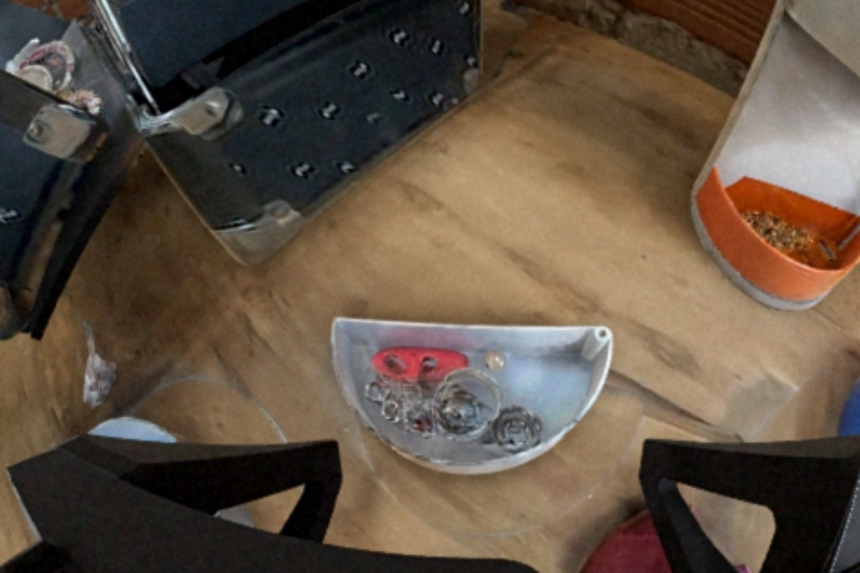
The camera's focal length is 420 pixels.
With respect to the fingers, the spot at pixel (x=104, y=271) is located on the left.
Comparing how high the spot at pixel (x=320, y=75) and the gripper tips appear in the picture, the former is higher.
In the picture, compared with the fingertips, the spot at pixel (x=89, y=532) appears lower.
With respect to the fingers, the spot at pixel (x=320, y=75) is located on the left.
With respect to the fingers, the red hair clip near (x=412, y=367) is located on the left.
